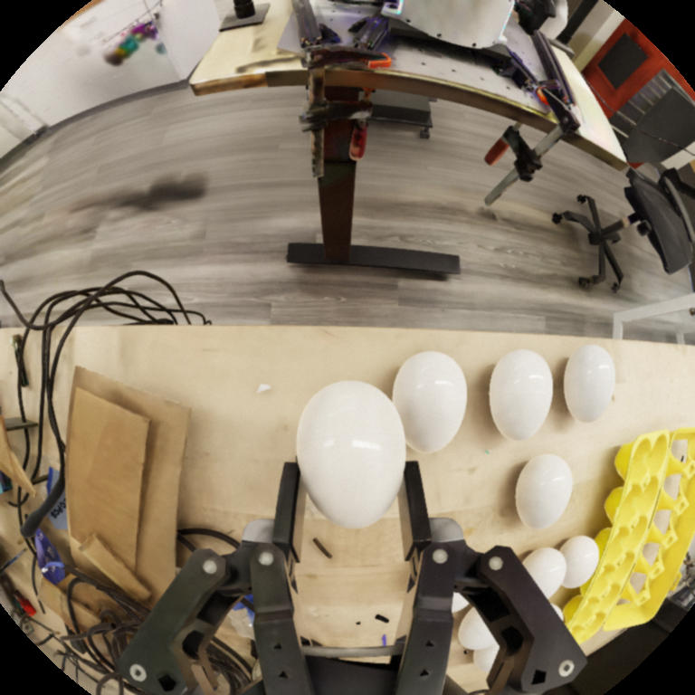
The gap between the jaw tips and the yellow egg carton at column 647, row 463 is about 13.7 inches.
